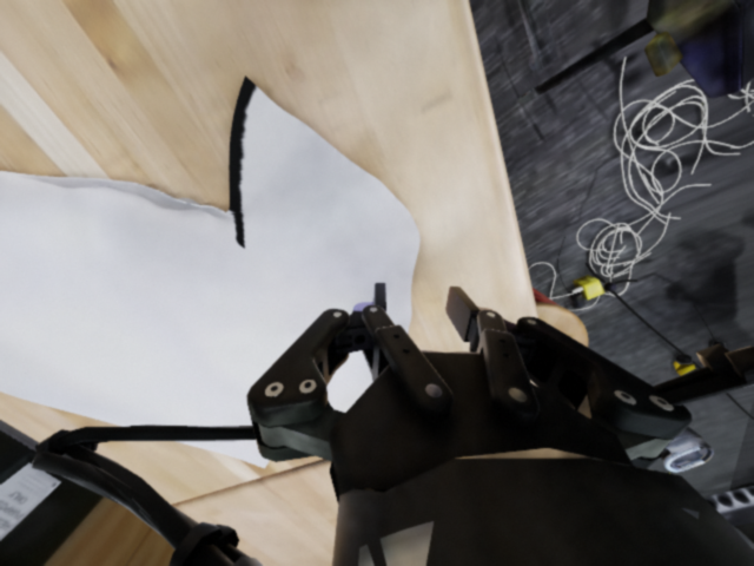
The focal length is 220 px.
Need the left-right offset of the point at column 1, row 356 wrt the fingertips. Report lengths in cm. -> left 39 cm
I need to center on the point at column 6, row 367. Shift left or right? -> left
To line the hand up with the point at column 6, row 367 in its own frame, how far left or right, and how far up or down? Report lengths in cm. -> left 40 cm, then down 9 cm
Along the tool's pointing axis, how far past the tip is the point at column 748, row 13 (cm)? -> about 7 cm
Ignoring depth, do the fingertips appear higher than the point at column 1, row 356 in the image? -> yes
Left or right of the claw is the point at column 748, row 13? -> right
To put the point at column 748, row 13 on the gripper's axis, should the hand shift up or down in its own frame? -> up
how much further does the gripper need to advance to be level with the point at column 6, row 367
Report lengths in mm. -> about 22 mm
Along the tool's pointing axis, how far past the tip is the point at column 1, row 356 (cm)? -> about 2 cm
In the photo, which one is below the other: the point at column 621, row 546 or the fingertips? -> the point at column 621, row 546
